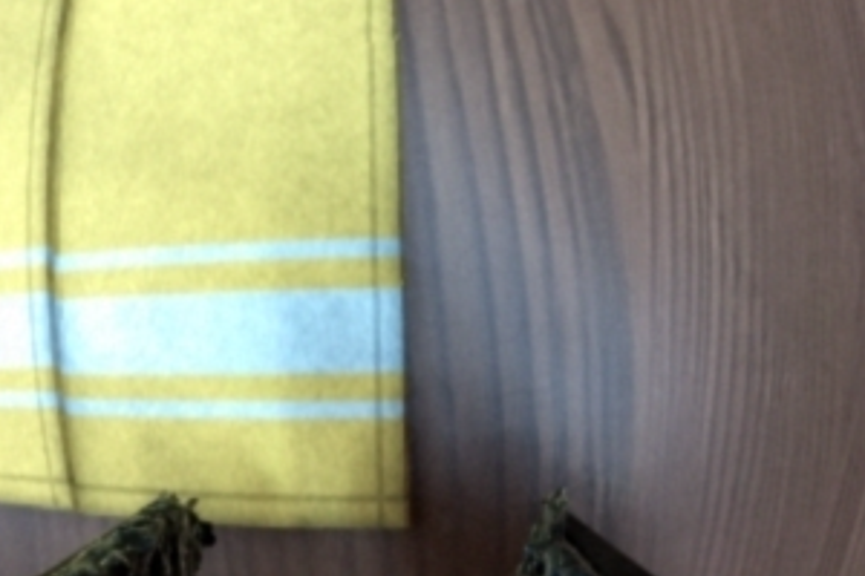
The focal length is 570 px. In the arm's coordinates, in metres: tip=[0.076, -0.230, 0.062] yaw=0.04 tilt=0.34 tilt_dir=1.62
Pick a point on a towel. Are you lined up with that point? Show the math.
Towel: at (93, 125)
Where the gripper would land: (369, 466)
Offset right in the picture ≈ -0.074 m
Offset up in the picture ≈ 0.084 m
Picture right, in the arm's axes = (cos(yaw), sin(yaw)) = (cos(0.04), sin(0.04)) = (0.999, 0.040)
Picture up, in the arm's axes = (-sin(yaw), cos(yaw)) = (-0.040, 0.999)
Move = offset right × picture right + offset up × picture up = -0.074 × (0.999, 0.040) + 0.084 × (-0.040, 0.999) = (-0.077, 0.081) m
New position = tip + move = (0.076, -0.230) + (-0.077, 0.081) = (-0.001, -0.149) m
Length of the move = √((-0.077)² + 0.081²) = 0.112 m
Lined up (within 0.02 m)? 0.112 ≥ 0.02, so no
